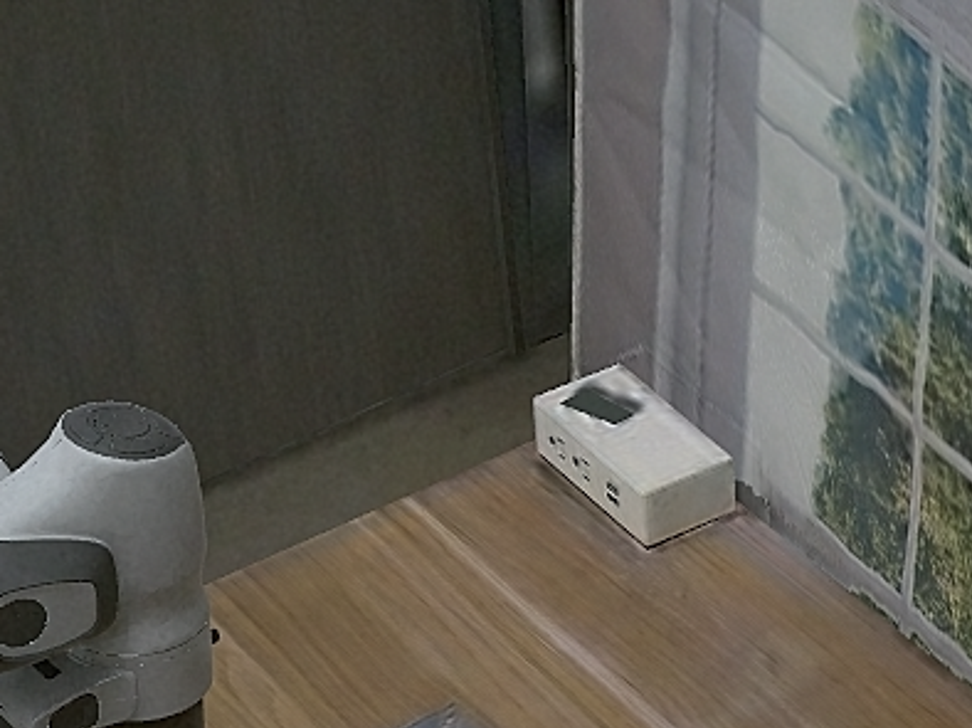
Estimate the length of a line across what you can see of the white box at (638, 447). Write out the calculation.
True size ≈ 8.1 cm
Opposite edges: (592, 501), (673, 409)
Size in pixels = sqrt((673 - 592)^2 + (501 - 409)^2) = 123 px
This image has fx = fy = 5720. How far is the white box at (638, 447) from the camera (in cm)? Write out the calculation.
Depth = focal length * true size / size in pixels = 5720 * 8.1 / 123 = 376.7 cm
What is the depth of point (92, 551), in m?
3.224
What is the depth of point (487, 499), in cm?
379.1
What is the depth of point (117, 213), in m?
5.098
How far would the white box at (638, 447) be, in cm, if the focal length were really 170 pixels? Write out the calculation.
Depth = focal length * true size / size in pixels = 170 * 8.1 / 123 = 11.2 cm
